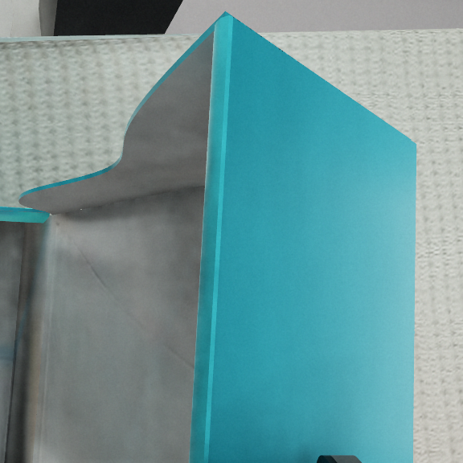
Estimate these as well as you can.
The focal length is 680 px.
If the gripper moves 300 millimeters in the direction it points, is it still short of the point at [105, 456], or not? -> no
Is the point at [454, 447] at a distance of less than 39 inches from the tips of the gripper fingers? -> yes
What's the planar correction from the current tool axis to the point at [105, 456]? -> left: 10 millimeters; down: 54 millimeters
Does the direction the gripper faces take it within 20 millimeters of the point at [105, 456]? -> no
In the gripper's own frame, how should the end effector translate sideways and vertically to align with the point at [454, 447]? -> right: 231 millimeters; down: 123 millimeters
